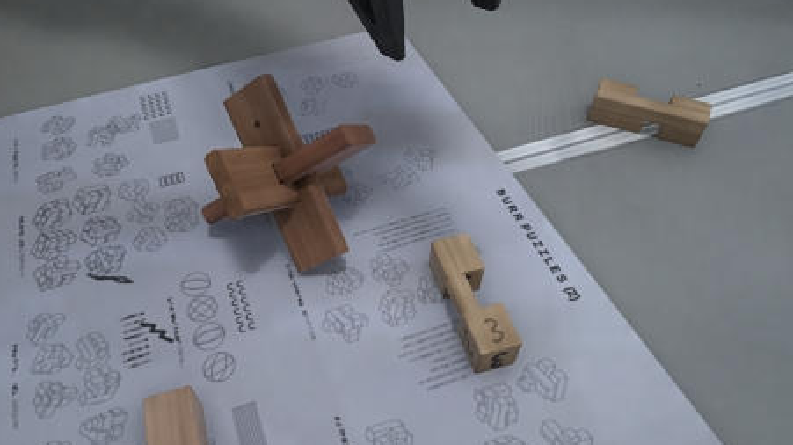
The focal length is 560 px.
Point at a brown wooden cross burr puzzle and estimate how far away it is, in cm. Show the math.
Position in the image: (303, 159)
Opposite edges: (279, 177), (370, 127)
Apparent span = √((370 - 279)² + (177 - 127)²) = 104 px
Real span ≈ 4.7 cm
Depth = focal length × real span / apparent span = 560 × 4.7 / 104 = 25.3 cm
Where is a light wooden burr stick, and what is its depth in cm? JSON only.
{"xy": [181, 442], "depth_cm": 20.6}
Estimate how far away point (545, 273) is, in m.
0.270
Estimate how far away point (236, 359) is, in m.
0.246
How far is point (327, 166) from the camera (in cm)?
25.6
